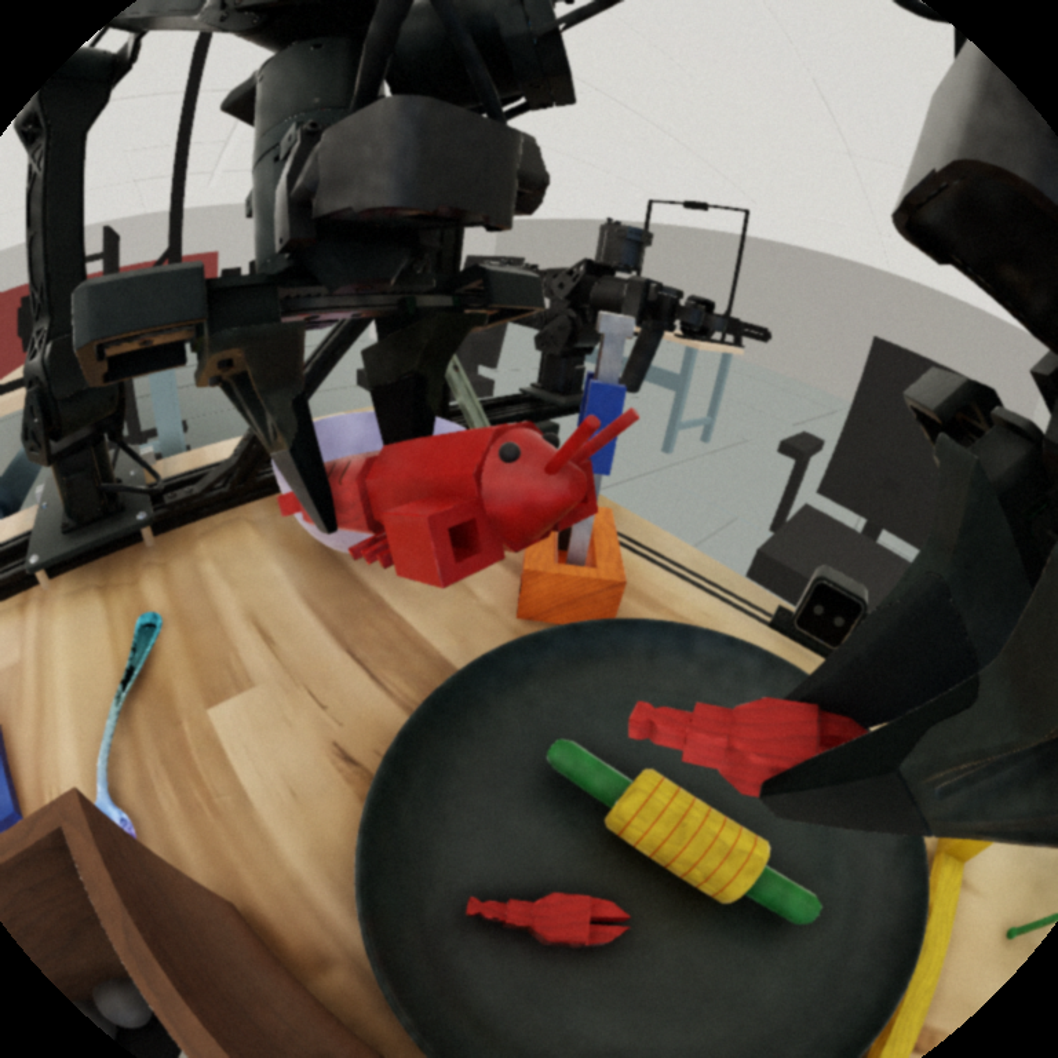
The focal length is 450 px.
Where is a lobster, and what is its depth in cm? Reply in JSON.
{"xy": [470, 499], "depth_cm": 9.7}
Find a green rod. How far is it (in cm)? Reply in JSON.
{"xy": [785, 904], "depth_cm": 11.4}
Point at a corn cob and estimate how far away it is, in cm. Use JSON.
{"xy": [710, 853], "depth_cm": 13.0}
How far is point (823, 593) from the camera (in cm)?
26.7
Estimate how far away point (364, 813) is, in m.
0.13
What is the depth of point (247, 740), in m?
0.18
